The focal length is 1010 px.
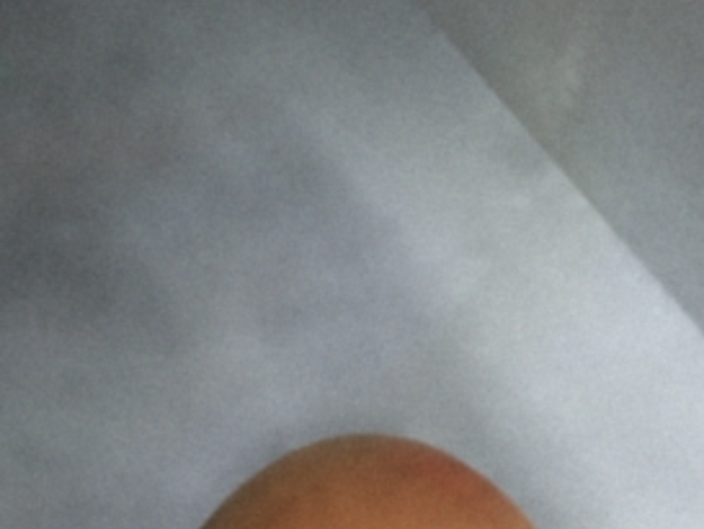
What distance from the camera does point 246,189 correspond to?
29.1 cm

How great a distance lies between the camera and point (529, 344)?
268mm

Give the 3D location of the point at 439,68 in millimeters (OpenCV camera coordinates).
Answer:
(28, -62, 315)

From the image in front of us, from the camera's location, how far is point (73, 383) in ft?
0.86

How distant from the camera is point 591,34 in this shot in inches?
9.81

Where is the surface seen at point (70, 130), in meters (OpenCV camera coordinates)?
(-0.085, -0.040, 0.301)

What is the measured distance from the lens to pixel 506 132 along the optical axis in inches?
11.91

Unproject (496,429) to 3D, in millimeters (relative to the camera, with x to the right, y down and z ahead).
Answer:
(36, 40, 257)

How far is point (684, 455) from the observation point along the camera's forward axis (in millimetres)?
254

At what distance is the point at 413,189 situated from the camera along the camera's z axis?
292 mm

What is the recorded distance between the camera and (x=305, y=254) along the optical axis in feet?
0.92

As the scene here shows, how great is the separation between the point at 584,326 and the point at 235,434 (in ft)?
0.31

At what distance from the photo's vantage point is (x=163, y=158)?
29.7cm
